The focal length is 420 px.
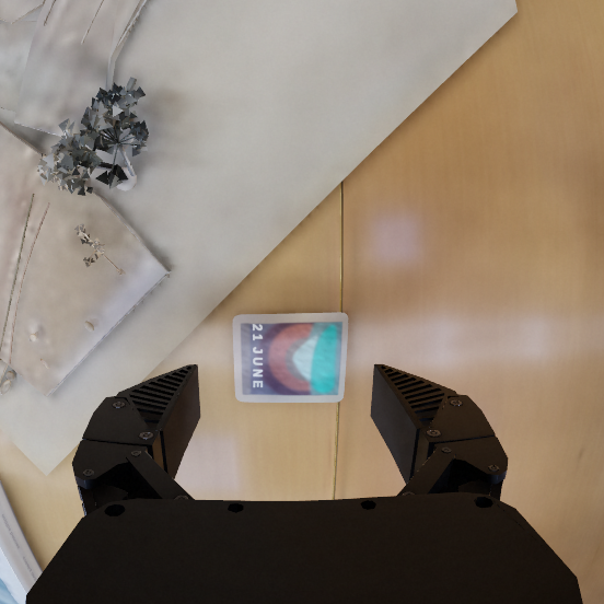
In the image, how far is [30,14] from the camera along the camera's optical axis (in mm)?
186

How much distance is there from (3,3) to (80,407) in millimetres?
280

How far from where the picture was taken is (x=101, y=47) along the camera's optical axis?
0.621 feet

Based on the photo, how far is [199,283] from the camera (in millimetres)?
224

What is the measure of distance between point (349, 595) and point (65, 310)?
0.22 metres

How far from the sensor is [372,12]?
7.93 inches

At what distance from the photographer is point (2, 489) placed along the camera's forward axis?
0.24 metres

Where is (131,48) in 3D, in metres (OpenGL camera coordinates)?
(-0.097, 0.146, -0.197)

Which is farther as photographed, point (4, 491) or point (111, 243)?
point (4, 491)

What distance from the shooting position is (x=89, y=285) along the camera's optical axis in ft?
0.70

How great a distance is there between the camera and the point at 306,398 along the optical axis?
242 mm

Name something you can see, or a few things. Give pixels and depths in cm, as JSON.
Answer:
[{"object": "architectural model", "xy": [94, 0], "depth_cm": 18.3}]

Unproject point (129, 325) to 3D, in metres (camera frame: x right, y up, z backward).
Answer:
(-0.098, -0.014, -0.225)

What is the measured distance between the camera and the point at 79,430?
0.778 feet

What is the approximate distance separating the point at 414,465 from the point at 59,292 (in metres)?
0.20

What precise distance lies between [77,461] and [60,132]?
0.607 ft

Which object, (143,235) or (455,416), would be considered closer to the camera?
(455,416)

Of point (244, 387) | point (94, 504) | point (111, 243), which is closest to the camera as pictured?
point (94, 504)
